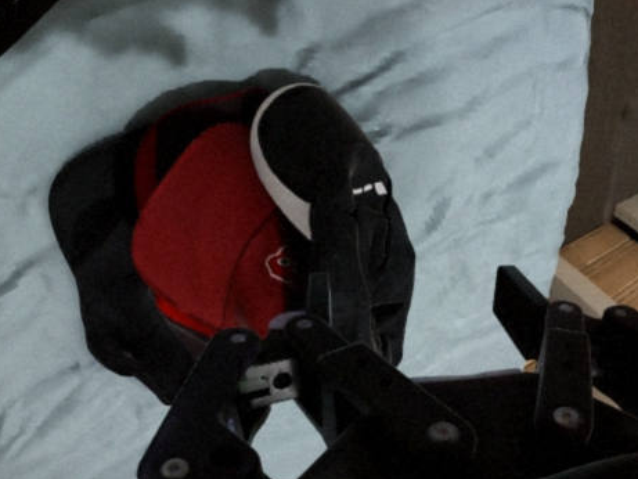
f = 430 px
Give me the range from the camera to the spot at pixel [191, 265]. Report lengths in cm. Leave out the unit.

28

how far away is the spot at pixel [251, 371] from the camera in this shot
Report lengths in cm. Leave out the unit.

11

is the spot at pixel [97, 119] behind the spot at pixel [422, 312] depth-wise

no

Report the point-to-point distance between the spot at pixel [137, 450] and the spot at pixel [251, 371]. Report lengths in cm. Leave out the unit.

58

